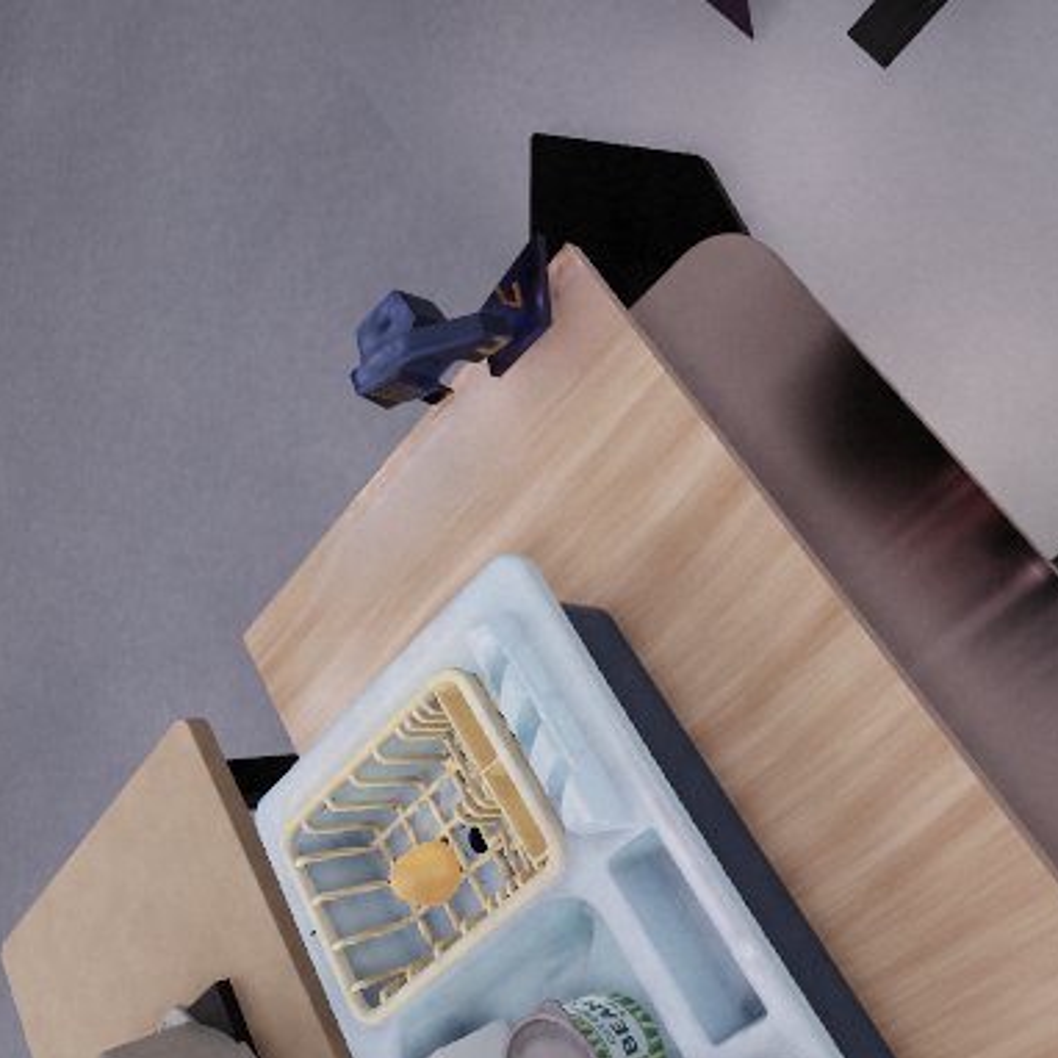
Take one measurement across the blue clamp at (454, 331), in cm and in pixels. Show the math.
Real size ≈ 13.0 cm
Edge pixels: (351, 372), (550, 294)
Apparent size = √((550 − 351)² + (372 − 294)²) = 214 px
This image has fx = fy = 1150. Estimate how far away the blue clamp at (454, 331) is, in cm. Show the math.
Depth = focal length × real size / apparent size = 1150 × 13.0 / 214 = 69.9 cm
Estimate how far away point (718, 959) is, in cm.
55.5
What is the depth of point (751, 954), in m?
0.504
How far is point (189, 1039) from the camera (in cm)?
86.6
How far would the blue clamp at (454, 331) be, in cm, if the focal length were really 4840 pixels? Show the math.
Depth = focal length × real size / apparent size = 4840 × 13.0 / 214 = 294.0 cm
